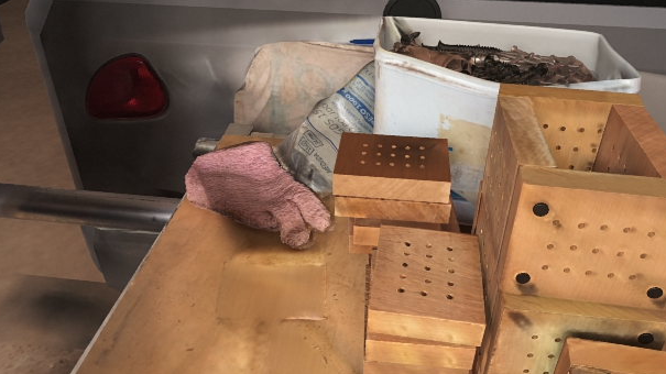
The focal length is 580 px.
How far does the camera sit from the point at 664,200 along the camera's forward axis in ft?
0.913

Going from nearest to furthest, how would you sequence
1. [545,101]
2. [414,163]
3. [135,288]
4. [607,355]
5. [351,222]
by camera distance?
[607,355] < [545,101] < [414,163] < [351,222] < [135,288]

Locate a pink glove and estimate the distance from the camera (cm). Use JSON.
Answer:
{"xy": [231, 187], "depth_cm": 61.7}

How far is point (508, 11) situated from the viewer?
0.808 m

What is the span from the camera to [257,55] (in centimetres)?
84.1

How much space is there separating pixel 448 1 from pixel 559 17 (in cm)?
15.3

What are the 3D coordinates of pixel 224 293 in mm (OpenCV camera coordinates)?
(-97, 95, 514)

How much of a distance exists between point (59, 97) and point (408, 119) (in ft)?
2.180

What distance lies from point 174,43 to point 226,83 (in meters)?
0.094

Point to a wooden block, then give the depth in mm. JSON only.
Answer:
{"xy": [428, 274], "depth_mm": 370}

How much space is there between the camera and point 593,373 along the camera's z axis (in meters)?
0.281

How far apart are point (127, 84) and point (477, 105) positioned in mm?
613

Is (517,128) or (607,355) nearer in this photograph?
(607,355)

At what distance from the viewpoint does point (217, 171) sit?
65.5 centimetres

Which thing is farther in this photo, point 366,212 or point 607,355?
point 366,212

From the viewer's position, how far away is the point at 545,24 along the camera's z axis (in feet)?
2.633

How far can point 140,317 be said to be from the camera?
0.489 metres

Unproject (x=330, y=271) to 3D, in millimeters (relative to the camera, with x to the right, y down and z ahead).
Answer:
(-2, 78, 539)

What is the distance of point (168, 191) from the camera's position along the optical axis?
40.13 inches
